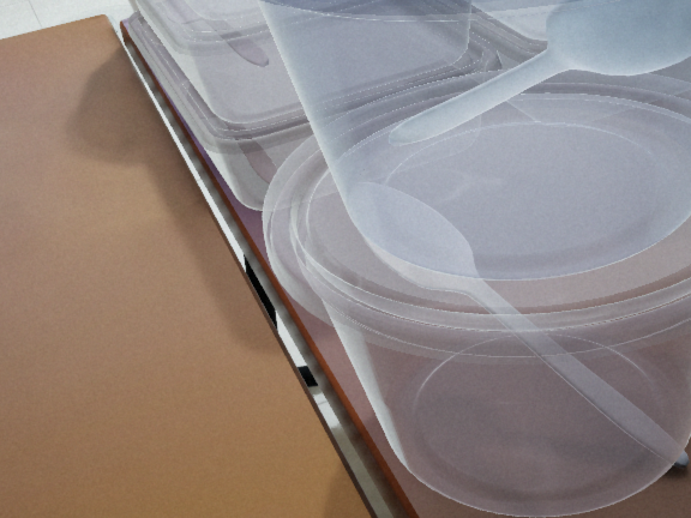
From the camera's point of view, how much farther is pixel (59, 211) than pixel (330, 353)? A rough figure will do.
4in.

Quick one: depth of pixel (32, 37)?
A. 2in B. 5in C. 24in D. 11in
C. 24in

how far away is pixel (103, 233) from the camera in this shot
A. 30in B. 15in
B. 15in

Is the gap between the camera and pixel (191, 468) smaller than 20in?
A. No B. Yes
B. Yes

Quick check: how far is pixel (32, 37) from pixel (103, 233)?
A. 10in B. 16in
A. 10in

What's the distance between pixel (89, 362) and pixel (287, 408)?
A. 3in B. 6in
A. 3in

